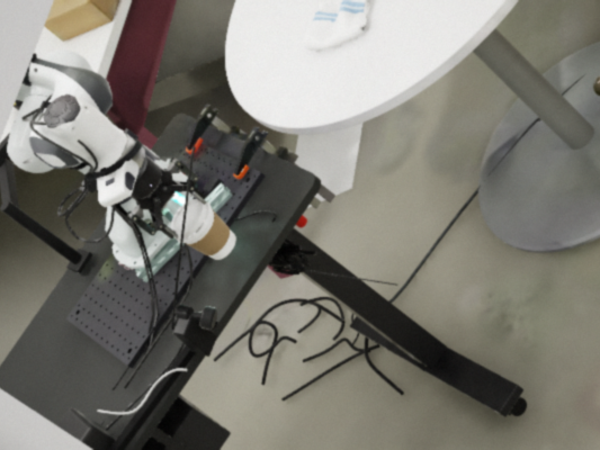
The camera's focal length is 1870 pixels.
Query: Find the depth of the point at (343, 344).
A: 9.34 meters
B: 4.53 meters
Result: B
Query: Which is nearer to us in this shot, the point at (471, 97) or the paper cup at (218, 242)?
A: the point at (471, 97)
B: the paper cup at (218, 242)
Result: B
Query: Need the closer of the point at (509, 407) and the point at (53, 17) to the camera.
A: the point at (509, 407)
B: the point at (53, 17)
Result: A
Query: From where this photo was taken, how far away is the point at (556, 299)?
A: 2.25 meters
B: 4.13 meters
Result: B
Query: What's the camera depth reading for the point at (135, 383)?
A: 1.85 meters
B: 3.59 meters
C: 6.98 meters
Result: B
